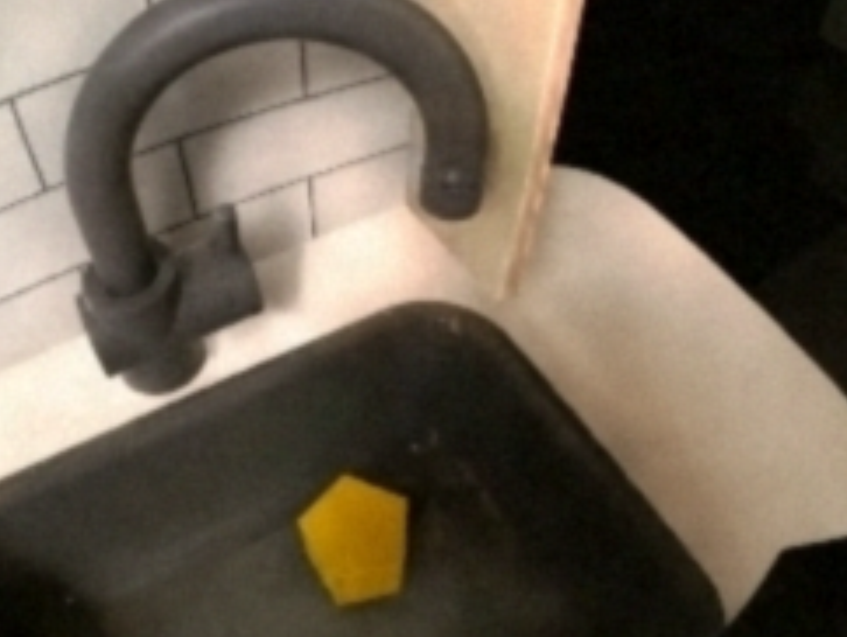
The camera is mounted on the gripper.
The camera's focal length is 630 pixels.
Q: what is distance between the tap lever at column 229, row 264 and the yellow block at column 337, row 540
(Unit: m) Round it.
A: approx. 0.10 meters
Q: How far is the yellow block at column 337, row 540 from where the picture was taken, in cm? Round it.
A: approx. 21 centimeters
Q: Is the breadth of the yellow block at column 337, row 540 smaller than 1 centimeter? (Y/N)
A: N
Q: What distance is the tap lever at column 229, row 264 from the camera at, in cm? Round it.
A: approx. 21 centimeters
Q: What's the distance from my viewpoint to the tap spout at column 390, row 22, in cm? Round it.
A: approx. 14 centimeters
